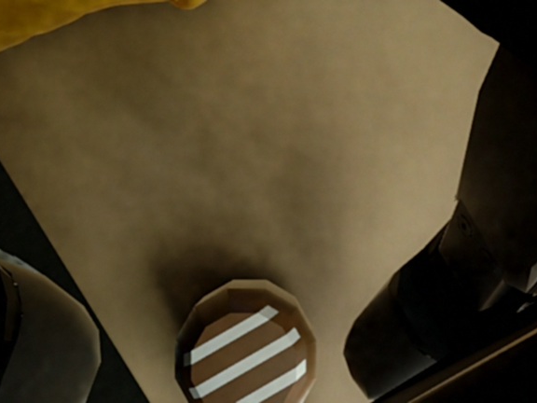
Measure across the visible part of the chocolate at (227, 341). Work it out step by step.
Real size ≈ 2.7 cm
Opposite edges: (175, 341), (316, 341)
Size in the image = 316 − 175 = 141 px
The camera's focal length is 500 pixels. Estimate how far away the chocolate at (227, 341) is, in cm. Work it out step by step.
Depth = focal length × real size ÷ size in the image = 500 × 2.7 ÷ 141 = 9.6 cm
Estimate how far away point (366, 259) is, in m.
0.11
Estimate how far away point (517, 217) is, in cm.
4.7
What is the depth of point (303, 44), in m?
0.12
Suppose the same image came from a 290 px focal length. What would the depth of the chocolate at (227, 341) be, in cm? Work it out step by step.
Depth = focal length × real size ÷ size in the image = 290 × 2.7 ÷ 141 = 5.6 cm
